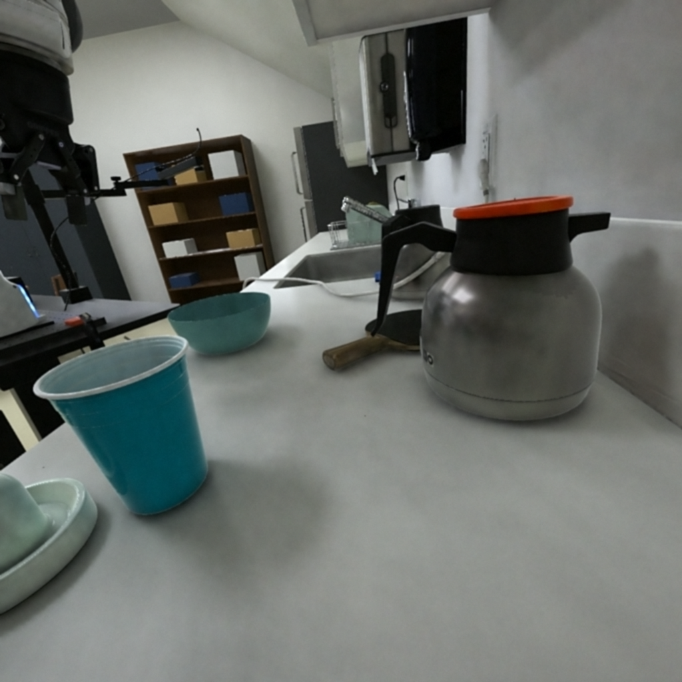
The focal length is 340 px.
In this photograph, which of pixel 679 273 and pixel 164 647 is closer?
pixel 164 647

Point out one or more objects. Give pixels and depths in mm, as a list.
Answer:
- blue cup (158,459): 237 mm
- teal bowl (216,319): 498 mm
- steel pot (509,282): 275 mm

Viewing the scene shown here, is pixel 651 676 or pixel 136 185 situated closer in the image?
pixel 651 676

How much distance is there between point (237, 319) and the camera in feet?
1.679

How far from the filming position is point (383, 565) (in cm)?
19.8

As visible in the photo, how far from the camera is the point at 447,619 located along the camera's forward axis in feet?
0.555

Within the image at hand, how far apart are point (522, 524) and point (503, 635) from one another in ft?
0.220

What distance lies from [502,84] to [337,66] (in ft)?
4.266

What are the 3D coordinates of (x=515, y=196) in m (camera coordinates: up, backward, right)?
(0.235, -0.547, 0.285)

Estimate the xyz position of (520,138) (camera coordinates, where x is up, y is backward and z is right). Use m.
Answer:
(0.309, -0.513, 0.275)

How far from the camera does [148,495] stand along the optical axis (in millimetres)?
244

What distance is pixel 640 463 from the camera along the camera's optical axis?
0.795 feet

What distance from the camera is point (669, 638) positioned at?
0.498 feet

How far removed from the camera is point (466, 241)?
0.299 m

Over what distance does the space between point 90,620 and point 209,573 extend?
6.5cm

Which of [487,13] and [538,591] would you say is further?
[487,13]

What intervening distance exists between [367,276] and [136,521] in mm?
1470

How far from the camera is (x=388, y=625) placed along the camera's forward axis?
6.68 inches
